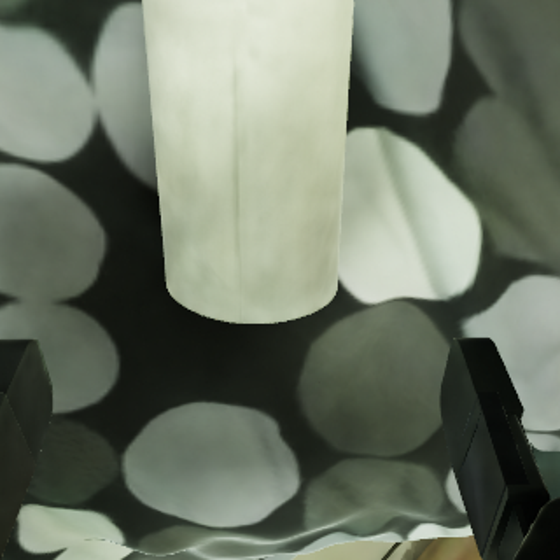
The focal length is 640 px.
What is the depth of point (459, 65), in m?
0.259
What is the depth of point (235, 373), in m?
0.275
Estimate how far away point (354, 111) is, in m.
0.251
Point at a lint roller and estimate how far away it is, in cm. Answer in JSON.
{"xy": [258, 69], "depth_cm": 16.9}
